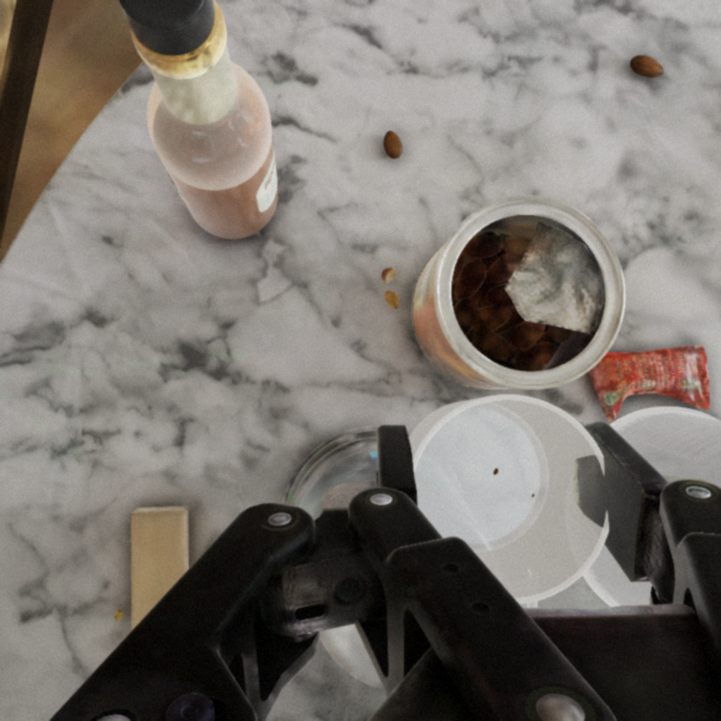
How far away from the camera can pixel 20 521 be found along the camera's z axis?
327mm

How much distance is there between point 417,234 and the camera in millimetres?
352

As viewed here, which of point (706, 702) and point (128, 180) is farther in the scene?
point (128, 180)

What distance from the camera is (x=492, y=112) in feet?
1.18

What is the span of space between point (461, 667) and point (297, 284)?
0.28 metres

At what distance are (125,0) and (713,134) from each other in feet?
1.07

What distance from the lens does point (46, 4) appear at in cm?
44.9

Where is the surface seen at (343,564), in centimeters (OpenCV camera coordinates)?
(-0.3, 3.6, 11.7)

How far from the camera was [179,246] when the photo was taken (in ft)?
1.12

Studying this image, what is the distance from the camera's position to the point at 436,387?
349mm

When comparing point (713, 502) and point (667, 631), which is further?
point (713, 502)

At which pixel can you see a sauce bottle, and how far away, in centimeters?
(222,176), 24.9 centimeters

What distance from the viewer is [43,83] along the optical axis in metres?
1.07

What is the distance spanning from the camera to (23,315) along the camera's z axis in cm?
33.2

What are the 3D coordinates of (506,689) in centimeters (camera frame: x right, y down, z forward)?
(1.6, 3.5, 7.1)

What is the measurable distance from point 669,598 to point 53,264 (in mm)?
312

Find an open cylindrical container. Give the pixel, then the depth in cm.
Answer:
(492, 314), 33.2 cm

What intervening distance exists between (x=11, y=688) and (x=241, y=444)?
0.522ft

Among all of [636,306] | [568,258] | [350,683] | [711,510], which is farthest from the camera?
[636,306]
